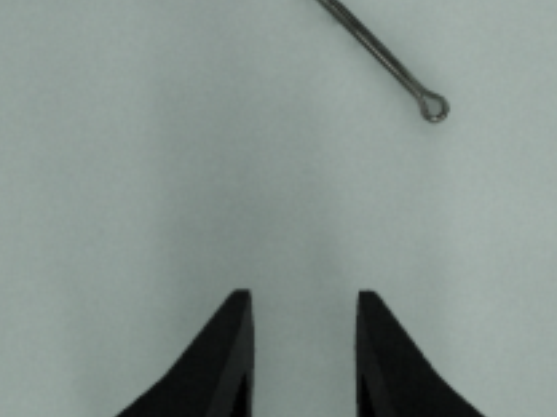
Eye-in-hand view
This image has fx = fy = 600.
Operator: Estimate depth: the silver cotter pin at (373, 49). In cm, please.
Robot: 15.1 centimetres from the camera.
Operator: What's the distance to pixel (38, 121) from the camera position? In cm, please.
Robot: Pixel (38, 121) sits about 16.0 centimetres away.
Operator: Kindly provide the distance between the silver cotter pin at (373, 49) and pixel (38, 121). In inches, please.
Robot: It comes to 3.7 inches.
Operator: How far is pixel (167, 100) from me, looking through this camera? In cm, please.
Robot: It's 15.8 centimetres away.
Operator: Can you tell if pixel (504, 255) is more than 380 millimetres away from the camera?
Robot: No
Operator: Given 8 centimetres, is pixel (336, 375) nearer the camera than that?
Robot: No
